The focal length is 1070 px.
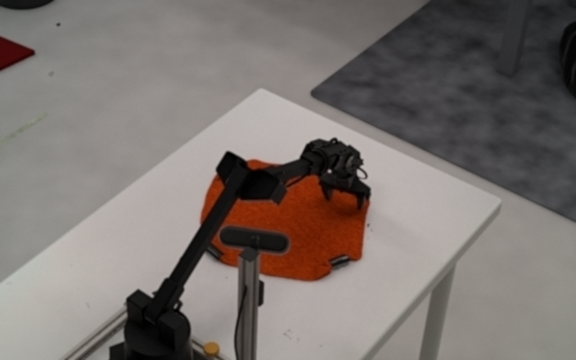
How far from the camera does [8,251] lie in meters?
2.926

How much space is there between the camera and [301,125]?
86.75 inches

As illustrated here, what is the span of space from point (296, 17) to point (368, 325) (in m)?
2.270

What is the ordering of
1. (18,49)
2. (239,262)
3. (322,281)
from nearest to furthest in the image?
(239,262), (322,281), (18,49)

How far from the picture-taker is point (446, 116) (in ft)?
11.383

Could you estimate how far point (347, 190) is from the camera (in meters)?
1.973

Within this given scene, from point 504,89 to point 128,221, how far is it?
196.6cm

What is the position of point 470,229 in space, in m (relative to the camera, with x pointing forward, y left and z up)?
(1.986, -0.337, -0.091)

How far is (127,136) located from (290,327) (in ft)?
5.487

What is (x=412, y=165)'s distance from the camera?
6.955ft

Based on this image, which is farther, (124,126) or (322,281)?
(124,126)

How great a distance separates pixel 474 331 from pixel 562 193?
64.6 cm

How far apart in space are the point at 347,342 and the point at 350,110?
1.783 meters

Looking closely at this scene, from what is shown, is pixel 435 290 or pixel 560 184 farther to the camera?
pixel 560 184

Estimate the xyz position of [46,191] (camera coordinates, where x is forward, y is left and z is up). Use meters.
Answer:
(3.120, 0.700, -0.034)

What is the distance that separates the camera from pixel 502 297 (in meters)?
2.872

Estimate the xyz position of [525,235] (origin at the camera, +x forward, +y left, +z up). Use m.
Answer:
(3.062, -0.676, -0.160)

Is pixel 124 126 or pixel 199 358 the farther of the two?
pixel 124 126

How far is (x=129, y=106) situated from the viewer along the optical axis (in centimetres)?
345.2

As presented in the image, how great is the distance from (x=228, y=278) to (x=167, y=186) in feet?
0.888

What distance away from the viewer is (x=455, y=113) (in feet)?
11.428

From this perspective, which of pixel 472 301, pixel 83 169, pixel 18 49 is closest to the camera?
pixel 472 301

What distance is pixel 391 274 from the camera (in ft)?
6.189
